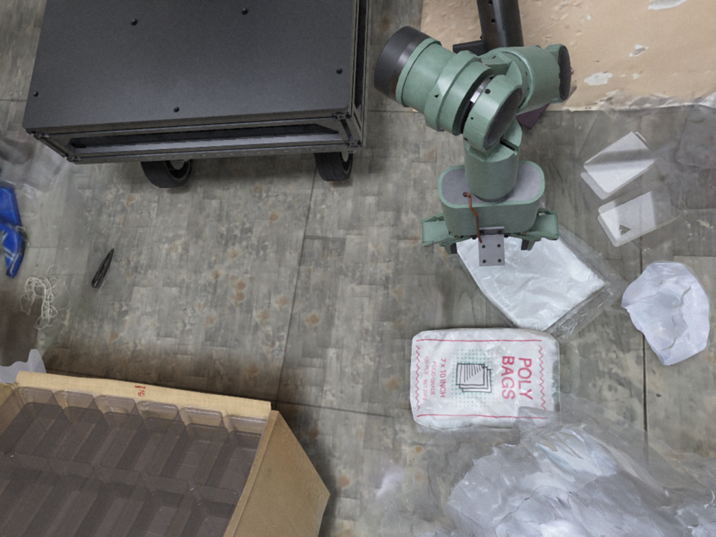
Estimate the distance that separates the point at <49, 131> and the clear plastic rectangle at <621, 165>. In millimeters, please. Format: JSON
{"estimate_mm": 969}
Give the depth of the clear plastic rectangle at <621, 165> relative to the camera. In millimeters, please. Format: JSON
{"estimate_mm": 1147}
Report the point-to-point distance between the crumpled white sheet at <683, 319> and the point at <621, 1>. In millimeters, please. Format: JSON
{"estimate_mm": 662}
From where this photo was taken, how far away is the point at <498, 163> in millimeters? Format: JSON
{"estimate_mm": 515}
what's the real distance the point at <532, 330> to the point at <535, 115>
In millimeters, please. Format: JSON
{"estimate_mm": 418}
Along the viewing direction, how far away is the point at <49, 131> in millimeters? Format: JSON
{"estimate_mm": 1020}
